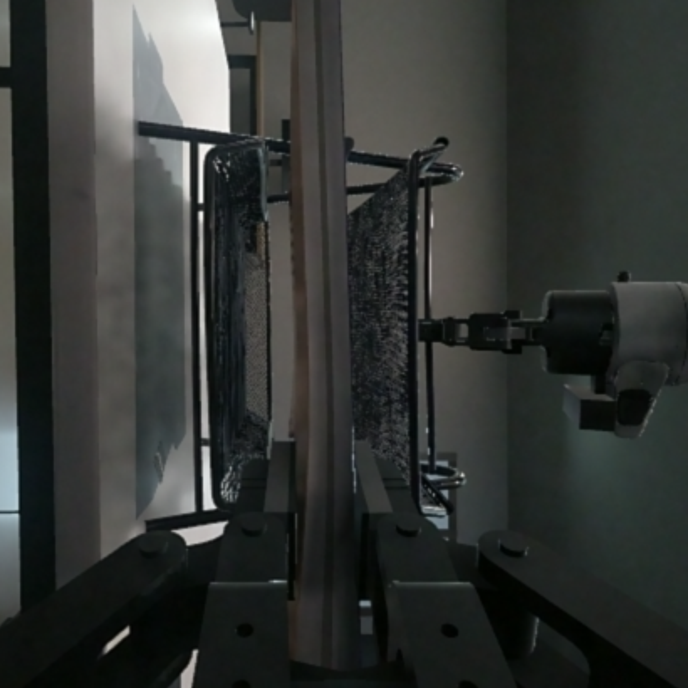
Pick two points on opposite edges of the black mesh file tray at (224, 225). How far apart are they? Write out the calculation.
True size ~ 27.2 cm
Opposite edges: (213, 131), (220, 521)
Size in pixels = sqrt((220 - 213)**2 + (521 - 131)**2) = 390 px
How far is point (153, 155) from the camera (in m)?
0.413
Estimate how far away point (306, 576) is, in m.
0.122
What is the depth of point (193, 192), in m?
0.379
